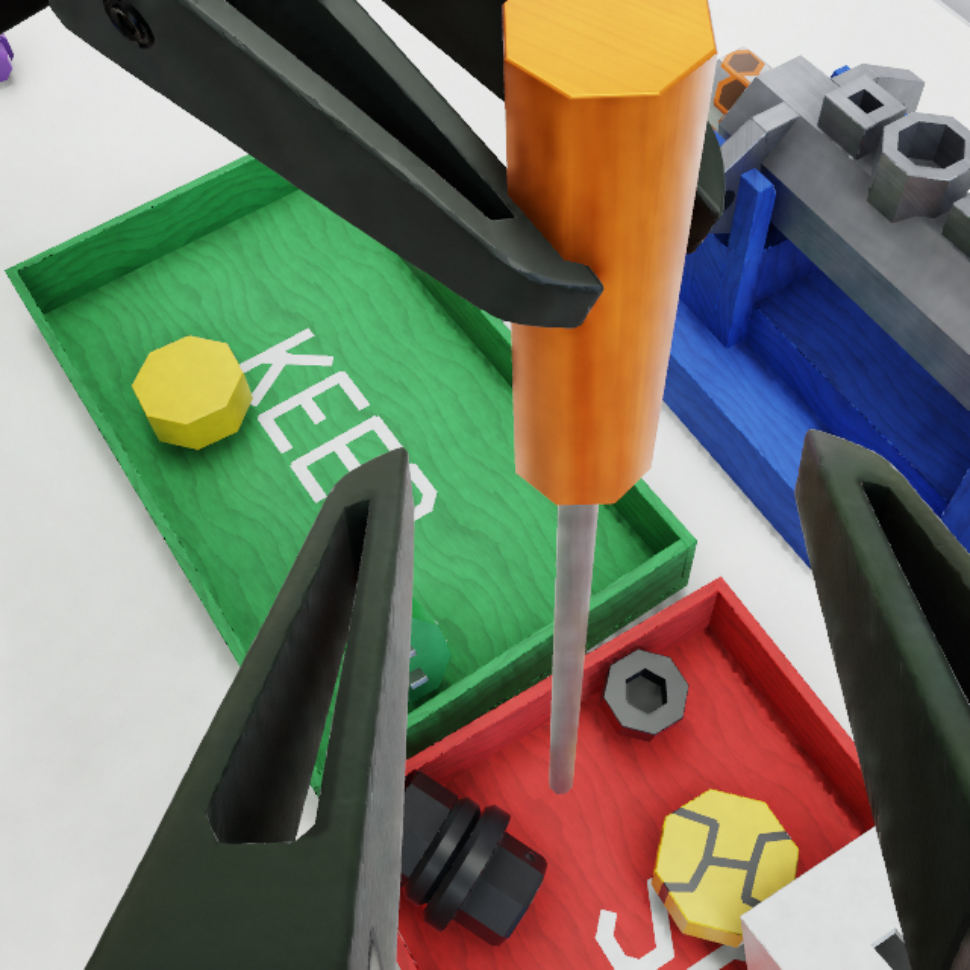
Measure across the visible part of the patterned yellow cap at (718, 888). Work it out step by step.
Physical size ≈ 4.0 cm
Opposite edges: (707, 939), (741, 797)
Size in pixels = √((741 − 707)² + (939 − 797)²) = 146 px
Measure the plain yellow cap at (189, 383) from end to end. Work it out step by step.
Physical size ≈ 4.1 cm
Opposite edges: (169, 344), (218, 440)
Size in pixels = √((218 − 169)² + (440 − 344)²) = 108 px
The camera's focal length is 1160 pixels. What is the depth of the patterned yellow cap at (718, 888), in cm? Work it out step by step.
Depth = focal length × physical size / size in pixels = 1160 × 4.0 / 146 = 31.8 cm
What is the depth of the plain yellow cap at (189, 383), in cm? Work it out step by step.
Depth = focal length × physical size / size in pixels = 1160 × 4.1 / 108 = 44.0 cm
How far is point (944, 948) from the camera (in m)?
0.087
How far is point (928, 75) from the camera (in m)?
0.533
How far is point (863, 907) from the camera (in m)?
0.299
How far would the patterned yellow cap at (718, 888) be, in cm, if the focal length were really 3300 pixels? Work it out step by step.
Depth = focal length × physical size / size in pixels = 3300 × 4.0 / 146 = 90.4 cm
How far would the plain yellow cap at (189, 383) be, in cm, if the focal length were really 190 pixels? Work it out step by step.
Depth = focal length × physical size / size in pixels = 190 × 4.1 / 108 = 7.2 cm
